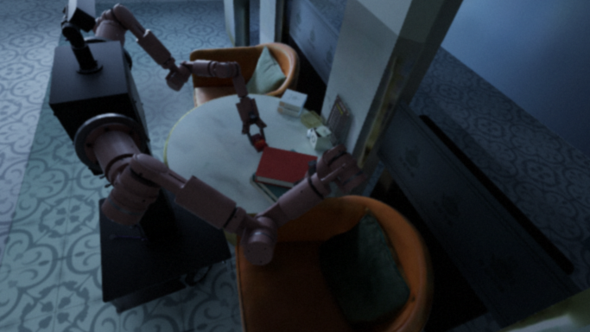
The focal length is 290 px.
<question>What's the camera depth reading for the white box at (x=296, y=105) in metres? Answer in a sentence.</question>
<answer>From the lens, the white box at (x=296, y=105) is about 1.53 metres away.</answer>
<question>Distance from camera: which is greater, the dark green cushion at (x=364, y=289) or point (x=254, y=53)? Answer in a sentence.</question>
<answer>Of the dark green cushion at (x=364, y=289) and point (x=254, y=53), the more distant from the viewpoint is point (x=254, y=53).</answer>
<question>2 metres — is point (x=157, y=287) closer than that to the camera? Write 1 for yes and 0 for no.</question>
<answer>1</answer>
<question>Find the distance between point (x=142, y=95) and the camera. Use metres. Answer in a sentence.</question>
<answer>From the lens, point (x=142, y=95) is about 2.66 metres away.</answer>
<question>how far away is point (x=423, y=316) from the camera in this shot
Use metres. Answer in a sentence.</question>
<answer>The z-distance from the camera to point (x=423, y=316) is 0.95 metres.</answer>
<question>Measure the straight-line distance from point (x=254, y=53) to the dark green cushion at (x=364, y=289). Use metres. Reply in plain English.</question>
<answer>Straight-line distance, point (x=254, y=53) to the dark green cushion at (x=364, y=289): 1.67 metres.</answer>
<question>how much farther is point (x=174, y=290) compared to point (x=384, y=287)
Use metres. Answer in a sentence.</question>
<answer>Relative to point (x=384, y=287), point (x=174, y=290) is further back by 0.36 metres.</answer>
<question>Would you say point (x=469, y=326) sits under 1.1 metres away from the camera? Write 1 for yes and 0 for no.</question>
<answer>0</answer>
